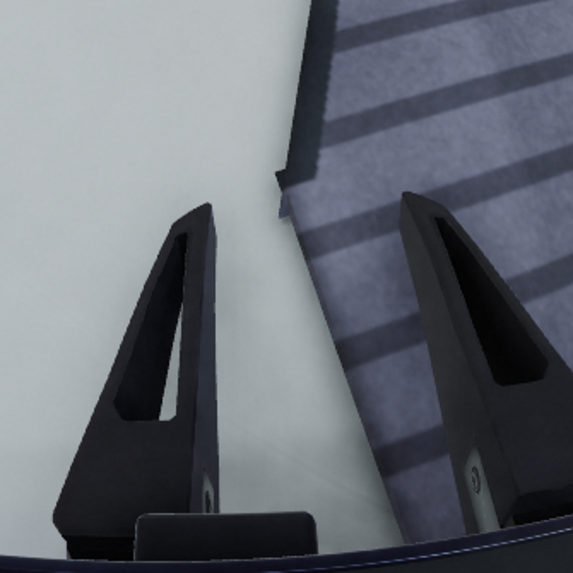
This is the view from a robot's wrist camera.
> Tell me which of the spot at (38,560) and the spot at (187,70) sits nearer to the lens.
spot at (38,560)
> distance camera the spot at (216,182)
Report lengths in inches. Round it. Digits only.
6
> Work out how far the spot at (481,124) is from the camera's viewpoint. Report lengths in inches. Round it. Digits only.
6
